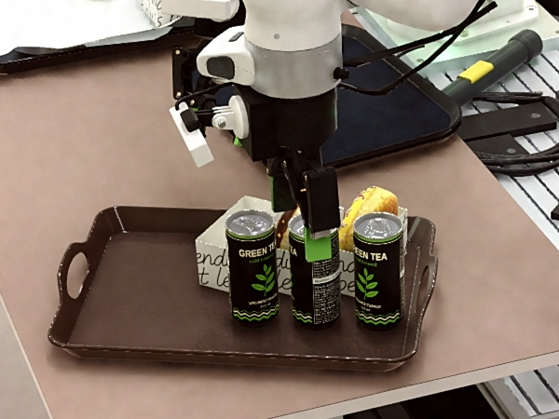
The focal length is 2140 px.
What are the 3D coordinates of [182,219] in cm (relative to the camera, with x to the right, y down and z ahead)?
(-11.1, 1.1, 245.1)

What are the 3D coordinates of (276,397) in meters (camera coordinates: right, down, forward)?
(-0.003, 0.191, 2.174)

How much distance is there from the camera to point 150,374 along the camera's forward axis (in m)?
2.218

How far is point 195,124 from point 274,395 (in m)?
0.368

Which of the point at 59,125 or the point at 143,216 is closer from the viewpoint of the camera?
the point at 143,216

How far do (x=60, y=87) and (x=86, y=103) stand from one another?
60 millimetres

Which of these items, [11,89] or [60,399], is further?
[11,89]

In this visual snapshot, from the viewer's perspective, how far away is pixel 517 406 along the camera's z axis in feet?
7.895

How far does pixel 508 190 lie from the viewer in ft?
9.193

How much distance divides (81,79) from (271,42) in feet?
3.091

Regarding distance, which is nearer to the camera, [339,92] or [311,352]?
[311,352]

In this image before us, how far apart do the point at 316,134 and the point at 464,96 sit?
3.448ft

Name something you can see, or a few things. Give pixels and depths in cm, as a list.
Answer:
- brown tray (122, 247): 243.1 cm
- black drink can (374, 269): 221.6 cm

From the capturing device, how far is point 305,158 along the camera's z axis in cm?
195.8

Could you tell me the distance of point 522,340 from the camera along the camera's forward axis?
2243mm

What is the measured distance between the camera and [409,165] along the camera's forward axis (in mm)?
2572

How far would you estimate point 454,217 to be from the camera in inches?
96.99

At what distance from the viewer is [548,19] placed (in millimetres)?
3187
